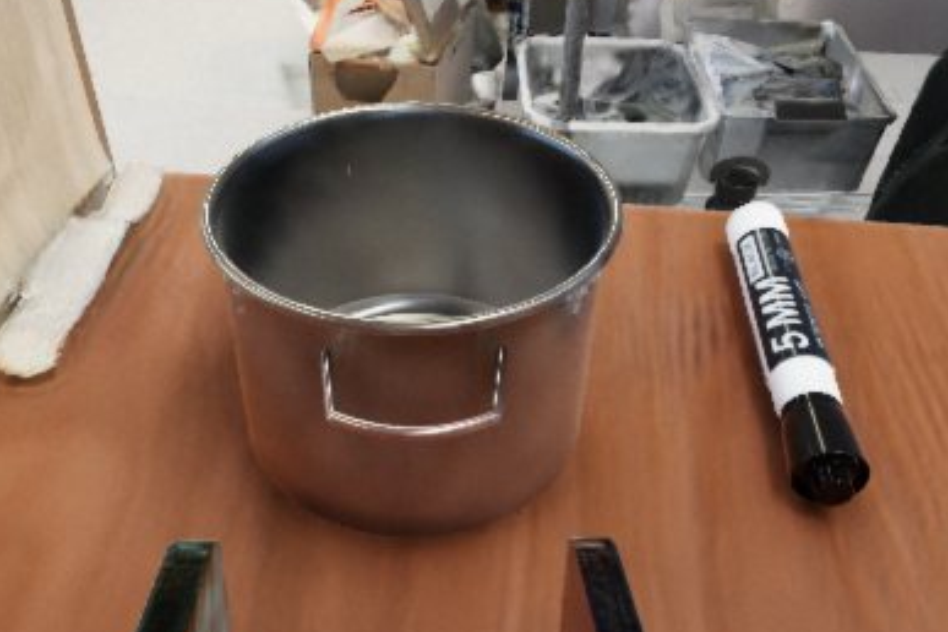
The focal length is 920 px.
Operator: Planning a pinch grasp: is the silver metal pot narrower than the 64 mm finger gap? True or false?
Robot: False.
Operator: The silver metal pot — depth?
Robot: About 185 mm.
